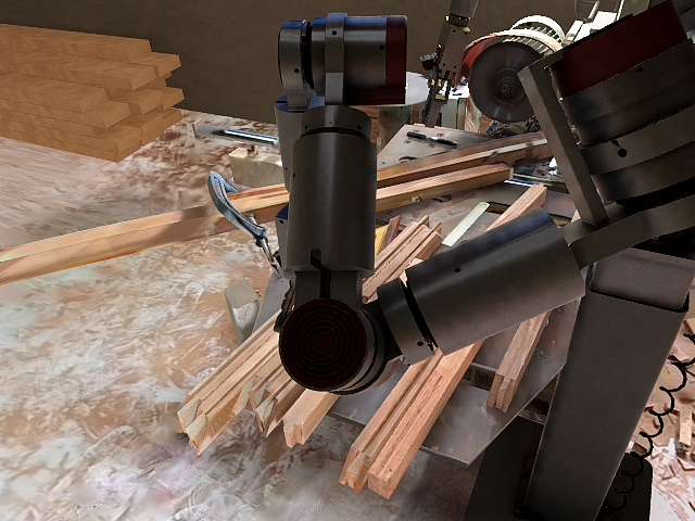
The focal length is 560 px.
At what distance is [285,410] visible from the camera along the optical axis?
767 mm

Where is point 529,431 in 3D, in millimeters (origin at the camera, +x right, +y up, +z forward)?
(522, -491, 1611)

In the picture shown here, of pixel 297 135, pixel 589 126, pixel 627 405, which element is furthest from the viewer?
pixel 627 405

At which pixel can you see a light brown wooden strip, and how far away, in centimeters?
[441, 181], 118.3 centimeters

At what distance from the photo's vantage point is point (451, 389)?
30.40 inches

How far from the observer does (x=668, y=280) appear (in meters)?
0.893

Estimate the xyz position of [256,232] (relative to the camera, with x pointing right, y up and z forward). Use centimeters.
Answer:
(-16.8, 5.1, 103.9)

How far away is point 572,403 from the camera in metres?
1.126

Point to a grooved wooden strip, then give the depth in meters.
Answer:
(205, 433), 0.729 meters

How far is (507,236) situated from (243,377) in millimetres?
468

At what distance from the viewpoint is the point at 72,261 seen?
1.056 meters

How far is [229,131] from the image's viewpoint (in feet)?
5.516

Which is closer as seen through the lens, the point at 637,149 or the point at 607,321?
the point at 637,149

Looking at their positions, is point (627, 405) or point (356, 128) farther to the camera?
point (627, 405)

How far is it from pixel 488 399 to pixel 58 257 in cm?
80.5

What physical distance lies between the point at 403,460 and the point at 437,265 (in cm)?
32.0

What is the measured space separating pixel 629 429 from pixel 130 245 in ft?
3.393

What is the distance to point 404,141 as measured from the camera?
1.405 m

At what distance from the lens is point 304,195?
437 millimetres
